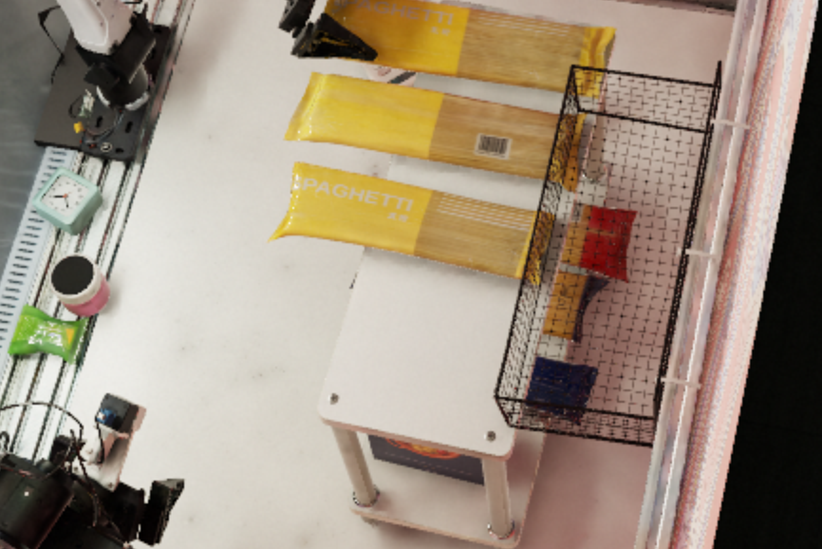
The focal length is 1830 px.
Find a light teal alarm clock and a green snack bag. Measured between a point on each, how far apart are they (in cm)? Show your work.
Light teal alarm clock: at (52, 204), depth ≈ 228.4 cm
Green snack bag: at (44, 327), depth ≈ 222.6 cm
Offset across the image ≈ 15.6 cm
Depth offset = 228.4 - 222.6 = 5.8 cm
Straight-line distance = √(offset across the image² + depth offset²) = √(15.6² + 5.8²) = 16.6 cm
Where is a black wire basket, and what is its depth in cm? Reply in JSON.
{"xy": [568, 86], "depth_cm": 179.6}
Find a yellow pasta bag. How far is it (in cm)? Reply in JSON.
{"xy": [462, 246], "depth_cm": 182.6}
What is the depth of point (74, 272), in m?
2.208
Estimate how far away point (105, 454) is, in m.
1.836
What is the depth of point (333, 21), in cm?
186.5
